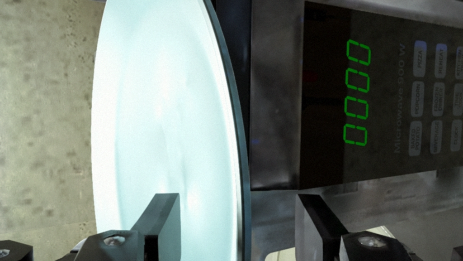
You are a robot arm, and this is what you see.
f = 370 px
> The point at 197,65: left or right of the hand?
left
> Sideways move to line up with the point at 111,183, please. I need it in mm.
left: 96 mm
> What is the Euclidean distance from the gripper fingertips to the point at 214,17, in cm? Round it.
7 cm
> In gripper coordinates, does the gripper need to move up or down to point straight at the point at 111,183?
down
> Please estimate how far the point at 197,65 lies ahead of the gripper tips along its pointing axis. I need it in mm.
48 mm
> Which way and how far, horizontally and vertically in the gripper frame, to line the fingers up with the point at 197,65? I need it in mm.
left: 17 mm / up: 53 mm
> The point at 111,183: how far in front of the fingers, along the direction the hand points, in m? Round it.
0.17 m
